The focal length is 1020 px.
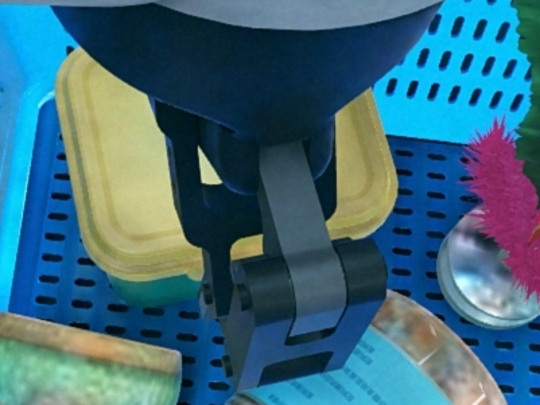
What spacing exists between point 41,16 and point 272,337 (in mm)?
190

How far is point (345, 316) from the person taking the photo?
7.30 inches

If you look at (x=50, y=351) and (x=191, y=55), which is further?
(x=50, y=351)

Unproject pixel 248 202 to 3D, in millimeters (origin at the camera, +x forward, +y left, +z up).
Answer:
(218, 5, 0)

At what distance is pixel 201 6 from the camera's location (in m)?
0.119

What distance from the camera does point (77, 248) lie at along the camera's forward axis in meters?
0.342

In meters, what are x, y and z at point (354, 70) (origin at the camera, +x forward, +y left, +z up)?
(0.159, -0.013, 0.020)

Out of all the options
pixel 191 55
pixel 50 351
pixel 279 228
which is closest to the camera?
pixel 191 55

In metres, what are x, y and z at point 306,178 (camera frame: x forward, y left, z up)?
(0.185, -0.007, 0.004)

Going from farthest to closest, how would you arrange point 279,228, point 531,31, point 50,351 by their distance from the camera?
point 50,351 → point 531,31 → point 279,228

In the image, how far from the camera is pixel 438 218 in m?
0.362

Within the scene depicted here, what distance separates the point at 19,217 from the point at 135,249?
89mm

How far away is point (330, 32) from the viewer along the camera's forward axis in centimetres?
14.0

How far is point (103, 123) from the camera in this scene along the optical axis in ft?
0.925

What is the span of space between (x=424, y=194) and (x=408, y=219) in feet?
0.038

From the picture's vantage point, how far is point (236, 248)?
0.911ft

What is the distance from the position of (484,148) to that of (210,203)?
108 mm

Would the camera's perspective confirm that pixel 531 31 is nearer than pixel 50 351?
Yes

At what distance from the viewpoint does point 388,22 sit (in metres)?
0.145

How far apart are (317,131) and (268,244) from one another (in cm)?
2.4

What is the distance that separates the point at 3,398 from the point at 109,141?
0.249 ft

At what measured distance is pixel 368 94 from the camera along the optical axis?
0.981ft
